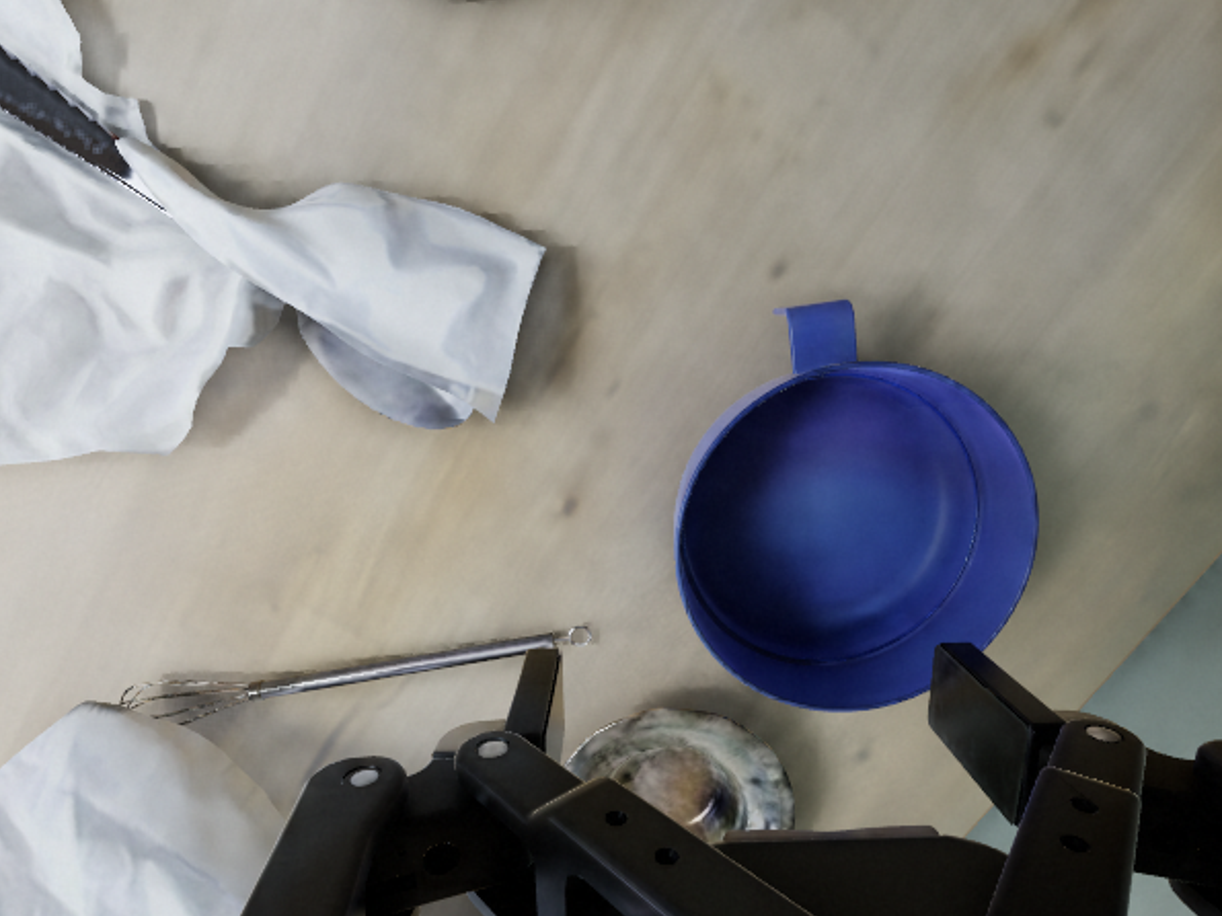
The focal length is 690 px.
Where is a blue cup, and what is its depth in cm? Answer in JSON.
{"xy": [804, 514], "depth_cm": 24.3}
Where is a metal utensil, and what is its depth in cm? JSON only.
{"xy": [456, 656], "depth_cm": 25.1}
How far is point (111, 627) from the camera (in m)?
0.25
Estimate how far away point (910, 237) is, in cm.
22.4
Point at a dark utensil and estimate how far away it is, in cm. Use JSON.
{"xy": [17, 89], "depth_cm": 20.2}
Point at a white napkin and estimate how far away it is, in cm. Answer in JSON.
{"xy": [85, 354], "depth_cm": 22.1}
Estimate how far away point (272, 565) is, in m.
0.25
